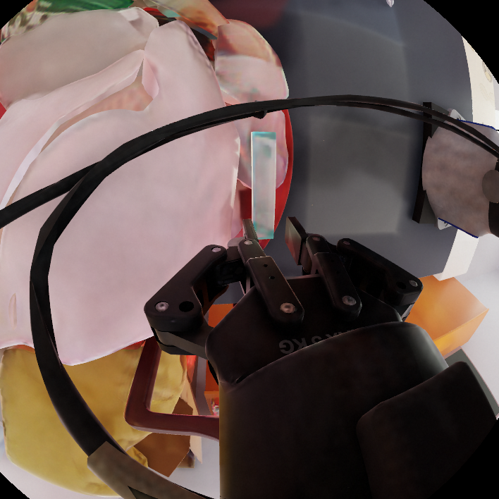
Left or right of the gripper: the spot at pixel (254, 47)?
Left.
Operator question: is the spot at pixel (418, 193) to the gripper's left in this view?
No.
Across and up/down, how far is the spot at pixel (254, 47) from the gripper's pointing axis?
Left 0.011 metres / up 0.145 metres.
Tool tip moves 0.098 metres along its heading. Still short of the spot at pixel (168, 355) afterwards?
No.
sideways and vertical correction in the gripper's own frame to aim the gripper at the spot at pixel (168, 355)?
Left 0.148 metres / down 0.301 metres.
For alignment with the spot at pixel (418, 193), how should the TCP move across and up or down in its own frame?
Right 0.234 metres / up 0.030 metres.
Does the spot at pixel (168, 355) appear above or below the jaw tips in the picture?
Below.
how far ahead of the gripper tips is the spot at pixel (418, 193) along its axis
0.067 metres.
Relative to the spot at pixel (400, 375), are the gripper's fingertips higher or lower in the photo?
Higher.
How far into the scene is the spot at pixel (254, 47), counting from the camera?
0.113 metres.
